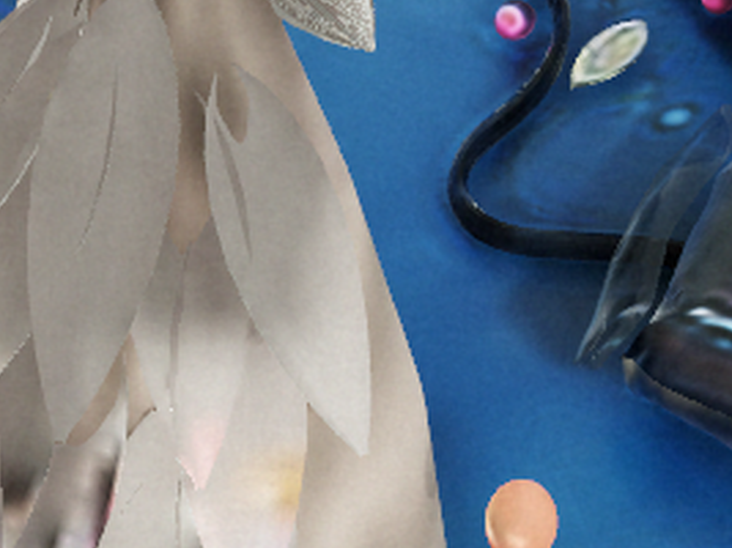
The camera is separated from the spot at pixel (138, 447) by 10.9 cm.
Comparing the cone-shaped tree decoration @ (190, 310) and the black cable @ (508, 239), the smaller distance from the camera belongs to the cone-shaped tree decoration.
The black cable @ (508, 239) and the cone-shaped tree decoration @ (190, 310) sit about 24.1 cm from each other.
In camera coordinates, the spot at pixel (168, 228) has a depth of 10.4 cm.
As for the spot at pixel (28, 264) and the spot at pixel (379, 494), the farther away is the spot at pixel (379, 494).
